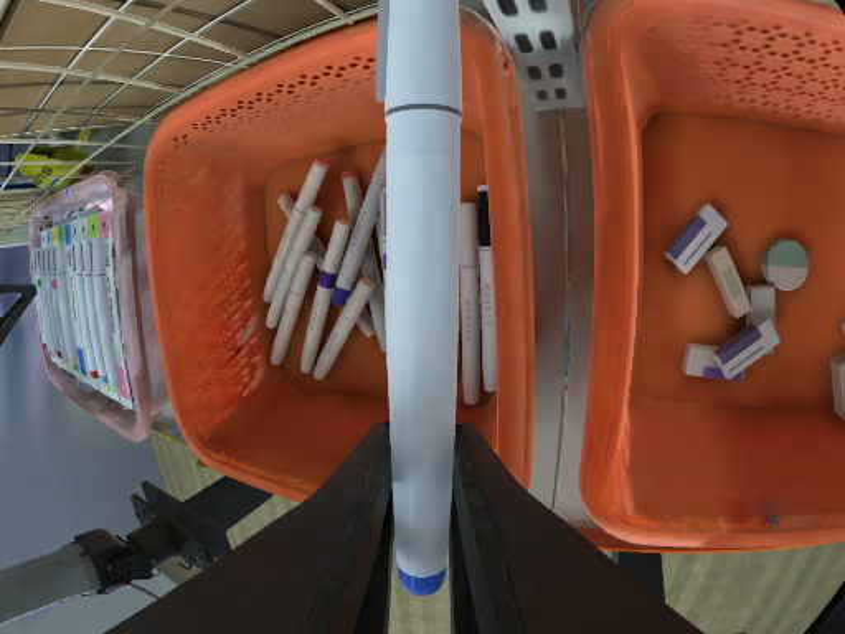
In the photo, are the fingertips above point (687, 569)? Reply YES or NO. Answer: YES
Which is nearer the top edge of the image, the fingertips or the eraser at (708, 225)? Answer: the eraser at (708, 225)
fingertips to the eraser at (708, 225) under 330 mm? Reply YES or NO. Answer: YES
